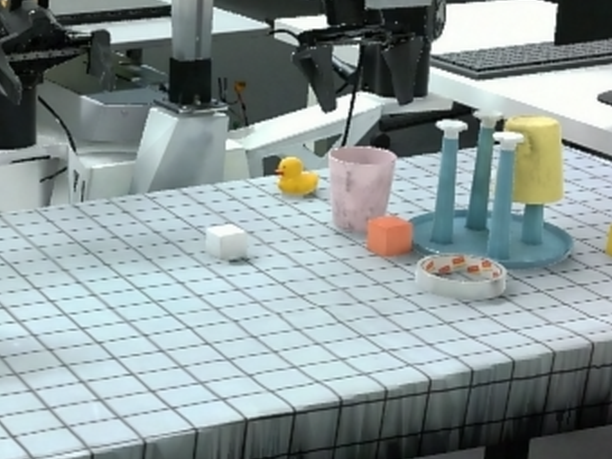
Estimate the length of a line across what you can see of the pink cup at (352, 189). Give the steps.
Real span ~ 6.7 cm
Opposite edges: (330, 189), (391, 189)
Span in the image = 391 - 330 = 61 px
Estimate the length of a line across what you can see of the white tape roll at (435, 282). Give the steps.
Real span ~ 8.9 cm
Opposite edges: (415, 272), (505, 281)
Span in the image = sqrt((505 - 415)**2 + (281 - 272)**2) = 90 px
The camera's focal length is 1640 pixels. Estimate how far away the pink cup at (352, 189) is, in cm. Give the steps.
Depth = focal length * real span / span in the image = 1640 * 6.7 / 61 = 180.1 cm
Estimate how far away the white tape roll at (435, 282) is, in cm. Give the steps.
Depth = focal length * real span / span in the image = 1640 * 8.9 / 90 = 162.2 cm
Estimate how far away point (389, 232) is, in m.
1.735
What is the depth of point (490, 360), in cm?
147.9
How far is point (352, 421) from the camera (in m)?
1.409
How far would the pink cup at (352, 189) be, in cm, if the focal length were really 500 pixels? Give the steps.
Depth = focal length * real span / span in the image = 500 * 6.7 / 61 = 54.9 cm
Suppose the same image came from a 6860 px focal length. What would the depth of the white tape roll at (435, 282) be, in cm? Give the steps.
Depth = focal length * real span / span in the image = 6860 * 8.9 / 90 = 678.4 cm
